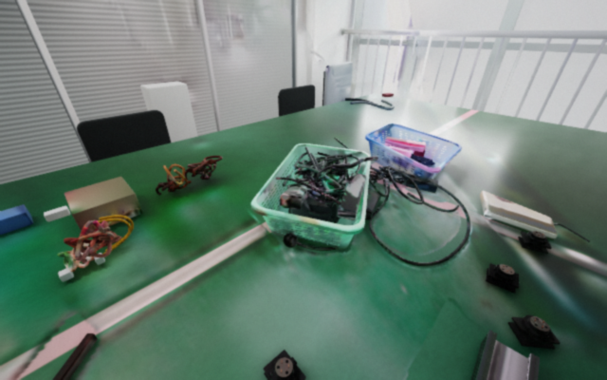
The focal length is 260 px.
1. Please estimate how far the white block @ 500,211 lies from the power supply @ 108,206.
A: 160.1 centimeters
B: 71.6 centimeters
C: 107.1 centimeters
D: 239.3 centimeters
C
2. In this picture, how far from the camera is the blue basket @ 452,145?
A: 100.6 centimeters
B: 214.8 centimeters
A
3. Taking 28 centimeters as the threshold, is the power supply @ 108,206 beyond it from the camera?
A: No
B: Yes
B
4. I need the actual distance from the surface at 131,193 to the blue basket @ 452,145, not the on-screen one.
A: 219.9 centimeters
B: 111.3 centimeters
B
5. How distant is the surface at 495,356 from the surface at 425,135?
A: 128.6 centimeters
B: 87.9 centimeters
B
